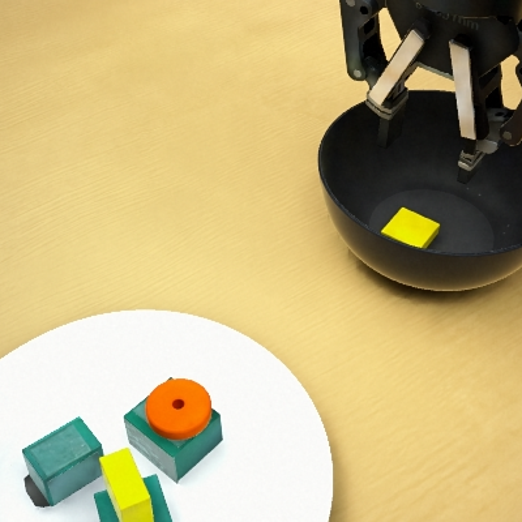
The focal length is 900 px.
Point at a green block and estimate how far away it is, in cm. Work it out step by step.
Pixel: (72, 444)
Edges: (44, 436), (77, 490)
Span in the image = sqrt((77 - 44)^2 + (490 - 436)^2) = 63 px
Real span: about 3.6 cm
Distance = focal length * real span / span in the image = 900 * 3.6 / 63 = 51.4 cm
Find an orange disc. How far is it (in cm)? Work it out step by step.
Pixel: (174, 394)
Edges: (144, 409), (211, 409)
Span in the image = 211 - 144 = 67 px
Real span: about 3.6 cm
Distance = focal length * real span / span in the image = 900 * 3.6 / 67 = 48.4 cm
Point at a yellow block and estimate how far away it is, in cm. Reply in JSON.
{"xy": [132, 496], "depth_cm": 44.1}
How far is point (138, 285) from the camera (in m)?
0.609
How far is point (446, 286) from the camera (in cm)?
58.5
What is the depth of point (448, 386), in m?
0.564
